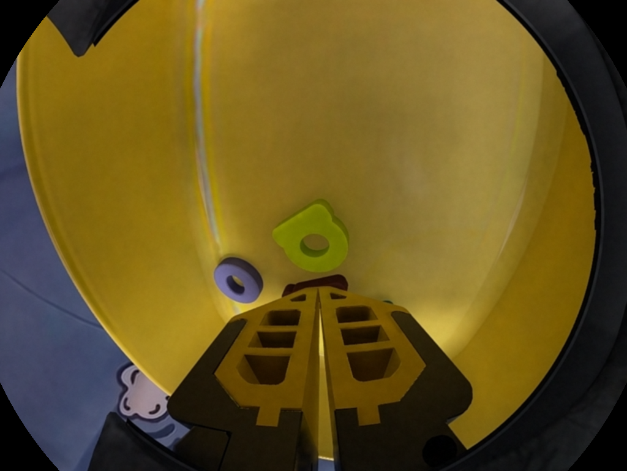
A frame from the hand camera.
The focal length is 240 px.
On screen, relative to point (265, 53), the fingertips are lower.
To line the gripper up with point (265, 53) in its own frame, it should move 2 centimetres left and 9 centimetres up.
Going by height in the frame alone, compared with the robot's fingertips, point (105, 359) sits lower.
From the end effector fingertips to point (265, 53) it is 9 centimetres.
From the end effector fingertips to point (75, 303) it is 22 centimetres.
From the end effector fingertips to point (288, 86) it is 8 centimetres.
